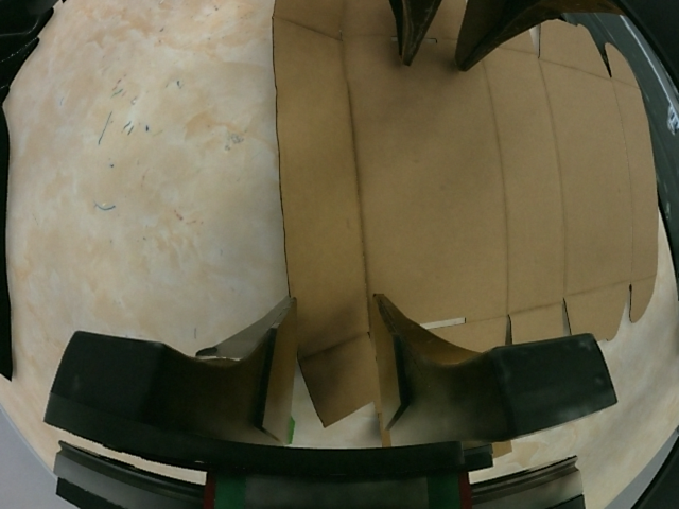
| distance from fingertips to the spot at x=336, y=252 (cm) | 2 |
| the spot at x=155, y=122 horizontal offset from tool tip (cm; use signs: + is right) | -11 |
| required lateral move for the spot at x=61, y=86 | left |
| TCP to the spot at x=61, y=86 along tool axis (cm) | 12 |
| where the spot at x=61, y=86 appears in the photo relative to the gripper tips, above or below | above |
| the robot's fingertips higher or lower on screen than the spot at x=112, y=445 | higher |
